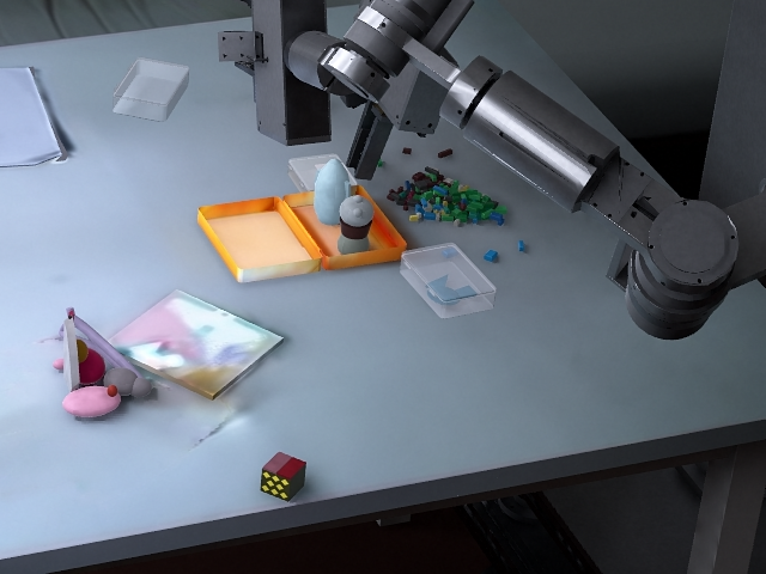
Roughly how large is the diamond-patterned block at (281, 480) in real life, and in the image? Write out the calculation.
Actual size ≈ 3.9 cm
Edge pixels: (275, 496), (291, 456)
Apparent size = √((291 - 275)² + (496 - 456)²) = 43 px
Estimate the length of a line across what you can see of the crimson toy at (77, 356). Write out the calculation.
Actual size ≈ 6.7 cm
Edge pixels: (63, 321), (89, 383)
Apparent size = √((89 - 63)² + (383 - 321)²) = 67 px
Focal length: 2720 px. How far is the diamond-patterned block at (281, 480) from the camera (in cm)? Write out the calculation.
Distance from the camera = focal length × actual size / apparent size = 2720 × 3.9 / 43 = 246.7 cm
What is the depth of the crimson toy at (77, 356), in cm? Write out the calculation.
Distance from the camera = focal length × actual size / apparent size = 2720 × 6.7 / 67 = 272.0 cm
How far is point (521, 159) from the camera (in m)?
2.27
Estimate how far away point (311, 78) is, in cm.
236.2
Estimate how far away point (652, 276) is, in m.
2.28
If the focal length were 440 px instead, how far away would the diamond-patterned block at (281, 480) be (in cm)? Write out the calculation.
Distance from the camera = focal length × actual size / apparent size = 440 × 3.9 / 43 = 39.9 cm
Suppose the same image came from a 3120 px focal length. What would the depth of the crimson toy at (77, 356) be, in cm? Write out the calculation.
Distance from the camera = focal length × actual size / apparent size = 3120 × 6.7 / 67 = 312.0 cm
